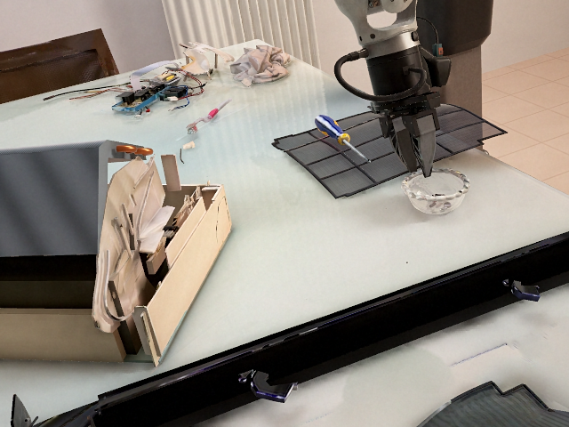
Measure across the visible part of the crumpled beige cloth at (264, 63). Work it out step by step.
True span ≈ 14.7 cm
Opposite edges: (230, 70), (290, 58)
Apparent span = √((290 - 230)² + (70 - 58)²) = 61 px
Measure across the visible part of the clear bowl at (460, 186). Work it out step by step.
True span ≈ 8.1 cm
Opposite edges: (404, 190), (468, 190)
Apparent span = 468 - 404 = 64 px
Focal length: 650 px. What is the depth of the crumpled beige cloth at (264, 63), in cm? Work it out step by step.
Depth = focal length × true span / apparent span = 650 × 14.7 / 61 = 156.6 cm
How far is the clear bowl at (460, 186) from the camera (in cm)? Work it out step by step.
Depth = focal length × true span / apparent span = 650 × 8.1 / 64 = 82.3 cm
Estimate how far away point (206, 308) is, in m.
0.77
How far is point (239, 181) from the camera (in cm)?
105.2
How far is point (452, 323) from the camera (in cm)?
66.9
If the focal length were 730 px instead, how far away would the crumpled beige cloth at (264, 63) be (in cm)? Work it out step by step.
Depth = focal length × true span / apparent span = 730 × 14.7 / 61 = 175.9 cm
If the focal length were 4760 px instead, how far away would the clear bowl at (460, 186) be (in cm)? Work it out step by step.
Depth = focal length × true span / apparent span = 4760 × 8.1 / 64 = 602.4 cm
